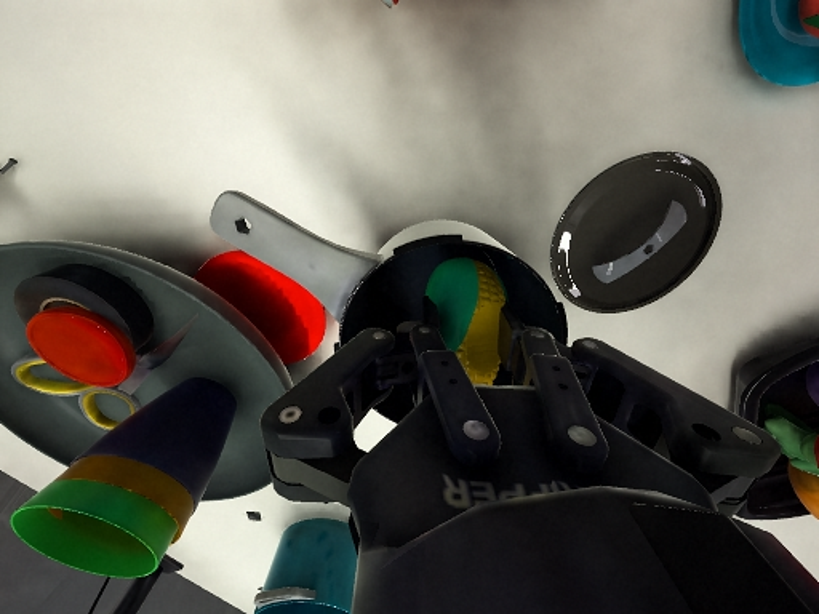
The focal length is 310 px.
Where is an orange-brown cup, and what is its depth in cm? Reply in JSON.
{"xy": [170, 493], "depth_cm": 18.4}
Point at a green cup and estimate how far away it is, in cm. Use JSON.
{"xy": [95, 541], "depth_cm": 19.9}
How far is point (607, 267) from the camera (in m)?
0.22
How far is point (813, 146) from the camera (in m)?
0.20
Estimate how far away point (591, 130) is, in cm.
19.0
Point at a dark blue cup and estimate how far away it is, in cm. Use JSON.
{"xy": [186, 443], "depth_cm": 20.5}
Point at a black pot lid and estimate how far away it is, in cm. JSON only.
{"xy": [608, 251], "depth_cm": 21.4}
